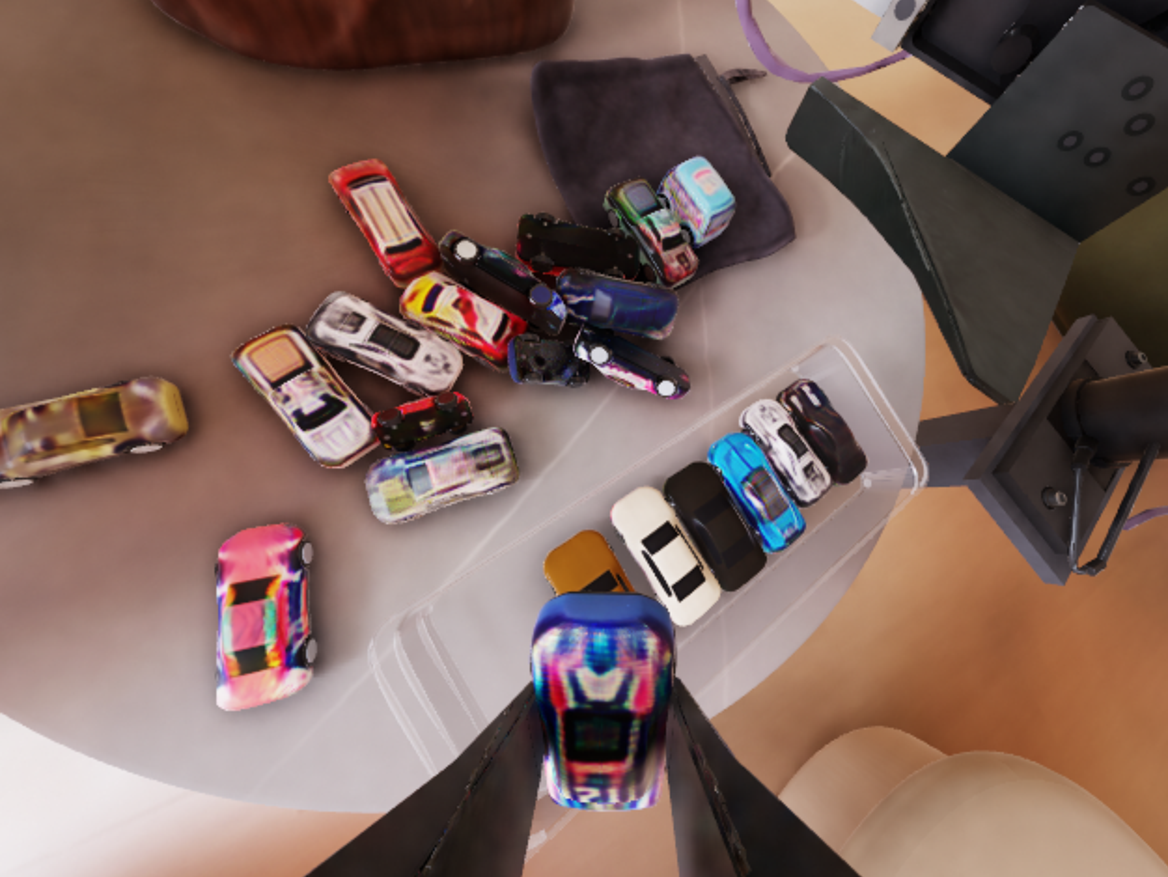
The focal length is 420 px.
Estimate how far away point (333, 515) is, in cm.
19.0
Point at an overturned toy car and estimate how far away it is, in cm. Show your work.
Position in the image: (620, 254)
Edge pixels: (517, 239), (639, 256)
Span in pixels = √((639 - 517)² + (256 - 239)²) = 123 px
Real span ≈ 6.7 cm
Distance = focal length · real span / span in pixels = 420 · 6.7 / 123 = 22.9 cm
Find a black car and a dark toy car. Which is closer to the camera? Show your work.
Black car: at (806, 398), depth ≈ 25.5 cm
Dark toy car: at (536, 299), depth ≈ 20.3 cm
Compare the depths: 20.3 < 25.5
Answer: dark toy car
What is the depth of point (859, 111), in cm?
14.1
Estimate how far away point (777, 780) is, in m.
0.599
